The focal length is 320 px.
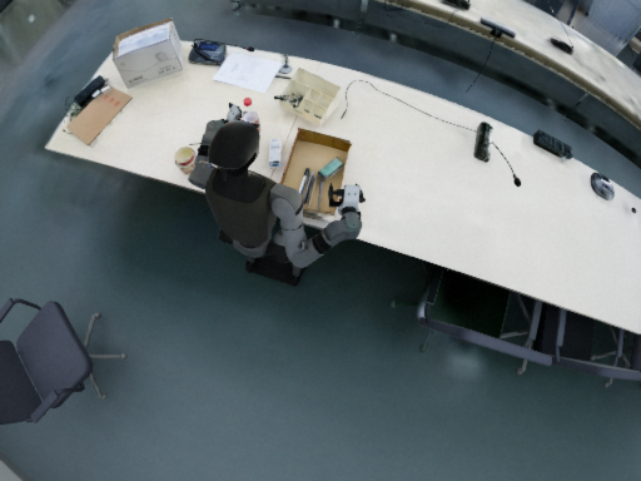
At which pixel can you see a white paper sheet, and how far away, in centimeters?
(253, 68), 141.0 centimeters

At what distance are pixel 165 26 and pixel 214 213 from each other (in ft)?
3.736

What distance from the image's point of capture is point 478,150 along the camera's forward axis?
1.318 metres

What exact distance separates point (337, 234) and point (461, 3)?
2.035m

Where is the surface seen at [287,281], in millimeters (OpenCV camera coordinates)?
(-194, 238, 1885)

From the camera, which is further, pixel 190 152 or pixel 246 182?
pixel 190 152

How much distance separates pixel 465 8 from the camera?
172.2cm

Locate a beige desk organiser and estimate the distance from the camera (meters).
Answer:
(321,99), 1.312 meters

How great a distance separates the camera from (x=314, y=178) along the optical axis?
1.250 metres

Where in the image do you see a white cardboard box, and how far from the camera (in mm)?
(165, 58), 1298 mm

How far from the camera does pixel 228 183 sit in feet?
2.768

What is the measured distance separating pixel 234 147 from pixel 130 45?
118.9 centimetres

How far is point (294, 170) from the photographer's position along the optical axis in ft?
4.155

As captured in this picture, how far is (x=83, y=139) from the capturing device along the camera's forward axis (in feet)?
4.137

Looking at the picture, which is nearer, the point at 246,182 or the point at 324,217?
the point at 246,182

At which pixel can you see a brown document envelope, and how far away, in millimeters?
[104, 105], 1332 millimeters

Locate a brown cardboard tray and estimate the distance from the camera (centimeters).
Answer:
(302, 155), 128.8 centimeters

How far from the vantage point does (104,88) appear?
52.54 inches

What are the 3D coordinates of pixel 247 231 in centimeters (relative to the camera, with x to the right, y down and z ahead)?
(-23.0, -2.9, 100.2)

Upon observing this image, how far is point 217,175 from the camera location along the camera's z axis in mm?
884

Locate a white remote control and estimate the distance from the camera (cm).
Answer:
(273, 149), 126.9 cm

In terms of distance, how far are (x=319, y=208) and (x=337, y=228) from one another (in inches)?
11.07

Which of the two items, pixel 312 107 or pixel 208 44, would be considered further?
pixel 208 44
